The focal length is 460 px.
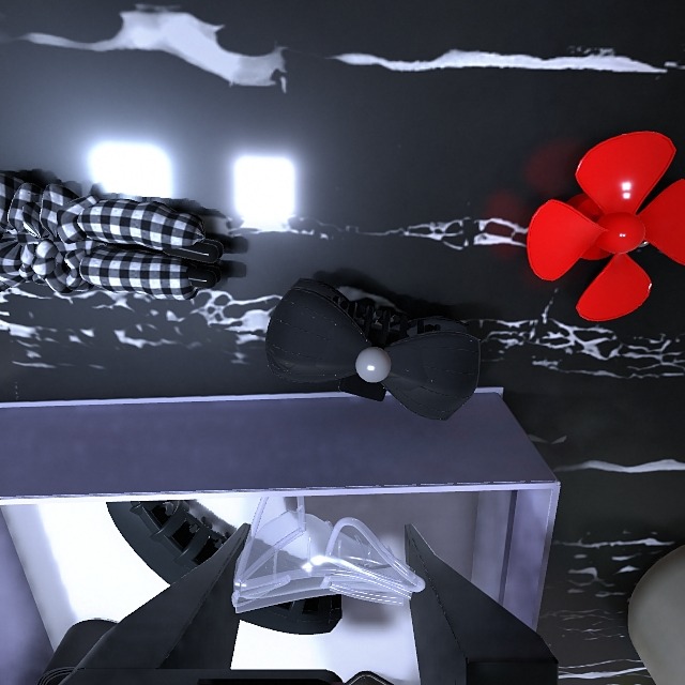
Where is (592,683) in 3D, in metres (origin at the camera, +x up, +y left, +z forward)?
(-0.190, -0.139, 0.256)

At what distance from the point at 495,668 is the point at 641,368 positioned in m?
0.138

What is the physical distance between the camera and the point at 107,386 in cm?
18.9

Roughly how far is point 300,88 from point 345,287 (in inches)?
2.69

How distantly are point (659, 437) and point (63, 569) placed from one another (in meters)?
0.279

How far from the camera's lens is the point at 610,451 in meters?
0.202

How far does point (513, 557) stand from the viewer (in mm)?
172

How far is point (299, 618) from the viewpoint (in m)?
0.206

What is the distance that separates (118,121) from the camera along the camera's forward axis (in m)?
0.154

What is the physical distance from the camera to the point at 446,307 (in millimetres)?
178

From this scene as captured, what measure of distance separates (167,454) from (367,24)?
0.502ft

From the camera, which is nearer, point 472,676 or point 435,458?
point 472,676

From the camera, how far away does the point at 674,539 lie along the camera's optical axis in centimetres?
22.0

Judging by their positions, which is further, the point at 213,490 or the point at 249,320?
the point at 249,320

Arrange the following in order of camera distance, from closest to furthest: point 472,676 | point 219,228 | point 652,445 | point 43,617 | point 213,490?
point 472,676 < point 213,490 < point 219,228 < point 652,445 < point 43,617

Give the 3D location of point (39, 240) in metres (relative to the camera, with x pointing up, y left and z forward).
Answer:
(0.033, 0.098, 0.149)

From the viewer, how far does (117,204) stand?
14.7 centimetres
